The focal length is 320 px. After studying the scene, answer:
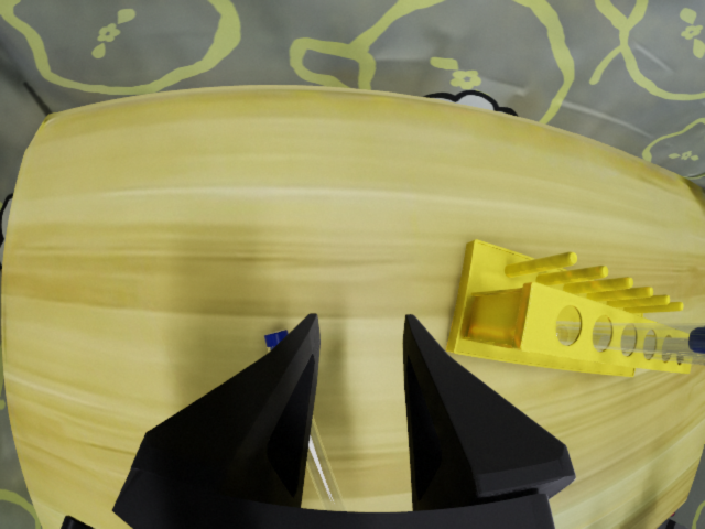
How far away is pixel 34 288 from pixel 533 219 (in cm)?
44.2

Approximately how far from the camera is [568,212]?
0.25 meters

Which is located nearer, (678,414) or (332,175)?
(332,175)

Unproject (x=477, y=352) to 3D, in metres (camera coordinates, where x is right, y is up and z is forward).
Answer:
(0.088, -0.062, 0.208)

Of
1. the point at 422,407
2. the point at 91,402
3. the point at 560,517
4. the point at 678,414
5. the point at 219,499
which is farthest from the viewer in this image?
the point at 678,414

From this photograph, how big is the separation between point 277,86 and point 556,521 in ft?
1.65

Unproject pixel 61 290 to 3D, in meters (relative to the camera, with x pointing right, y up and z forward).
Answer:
(-0.240, -0.021, 0.186)

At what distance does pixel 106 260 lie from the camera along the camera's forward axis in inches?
7.68

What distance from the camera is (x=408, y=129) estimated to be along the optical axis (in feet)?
0.78

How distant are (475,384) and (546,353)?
10.5 centimetres

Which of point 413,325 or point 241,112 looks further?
point 241,112

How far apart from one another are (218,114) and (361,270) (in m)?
0.17

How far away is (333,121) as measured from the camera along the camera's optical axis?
23.0 centimetres

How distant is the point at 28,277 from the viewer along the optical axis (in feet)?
0.59

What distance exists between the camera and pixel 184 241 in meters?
0.20

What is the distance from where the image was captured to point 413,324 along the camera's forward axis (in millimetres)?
100

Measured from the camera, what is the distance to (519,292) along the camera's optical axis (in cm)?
15.9
